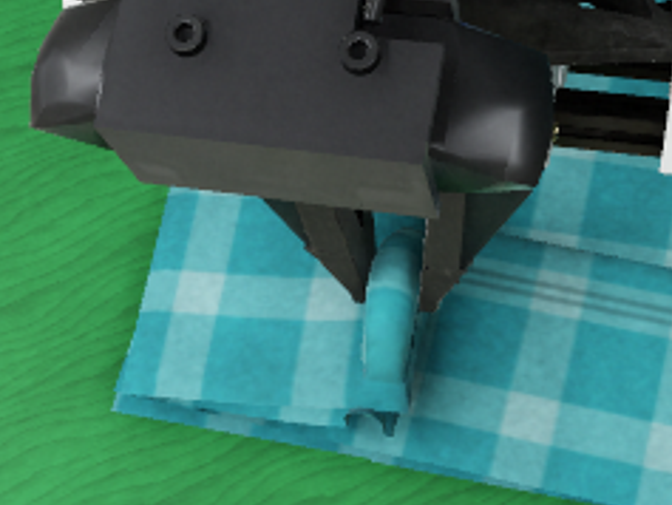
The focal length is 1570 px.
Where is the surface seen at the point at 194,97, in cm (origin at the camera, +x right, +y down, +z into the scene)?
(-2.3, -2.5, 26.0)

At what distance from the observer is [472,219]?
0.380 meters

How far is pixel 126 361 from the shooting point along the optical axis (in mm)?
451

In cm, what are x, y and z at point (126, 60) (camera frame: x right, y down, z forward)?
(-3.5, -3.2, 26.4)

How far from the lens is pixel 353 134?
0.254 meters

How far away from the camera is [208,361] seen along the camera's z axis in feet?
1.446

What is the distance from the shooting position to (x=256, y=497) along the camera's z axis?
438 mm

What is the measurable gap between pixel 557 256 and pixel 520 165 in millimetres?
207

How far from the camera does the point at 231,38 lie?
0.262 meters

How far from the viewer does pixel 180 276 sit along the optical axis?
45.6cm

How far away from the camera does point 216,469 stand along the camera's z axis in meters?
0.443

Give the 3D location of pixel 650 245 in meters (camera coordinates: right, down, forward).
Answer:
(0.092, -0.002, 0.462)

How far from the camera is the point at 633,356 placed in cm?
44.5
